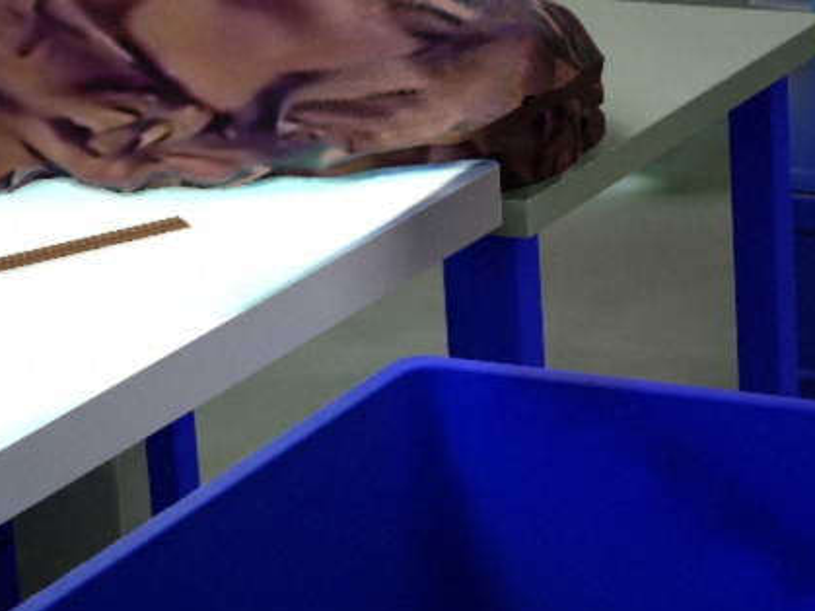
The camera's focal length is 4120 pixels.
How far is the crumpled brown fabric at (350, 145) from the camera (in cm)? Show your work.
Real size ≈ 33.3 cm
Edge pixels: (68, 167), (577, 128)
Size in pixels = √((577 - 68)² + (167 - 128)²) = 510 px
Depth = focal length × real size / size in pixels = 4120 × 33.3 / 510 = 269.0 cm
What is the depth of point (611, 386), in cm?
243.7
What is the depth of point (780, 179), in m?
3.095
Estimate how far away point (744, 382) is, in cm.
314.9
